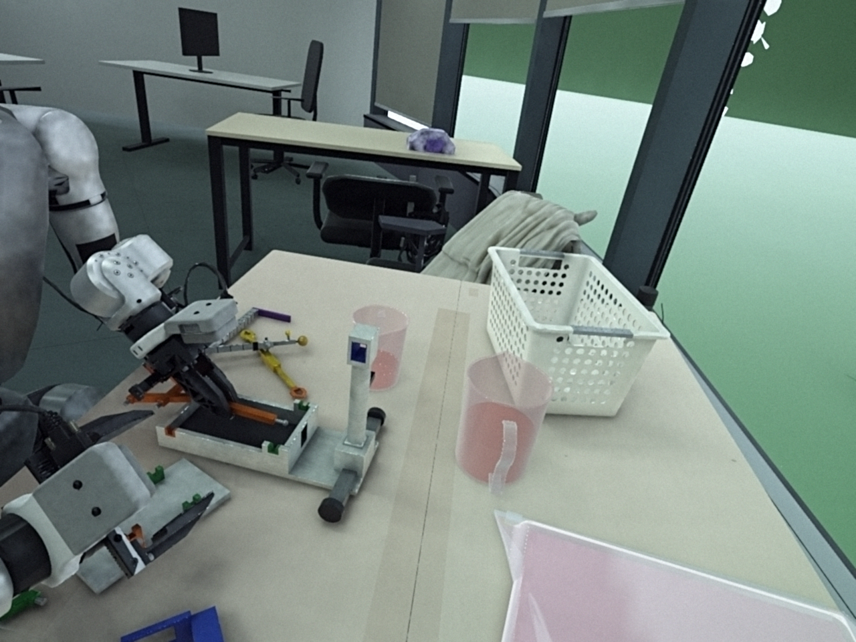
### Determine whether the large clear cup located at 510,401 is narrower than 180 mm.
yes

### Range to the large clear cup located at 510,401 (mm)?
604

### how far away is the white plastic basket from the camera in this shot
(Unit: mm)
675

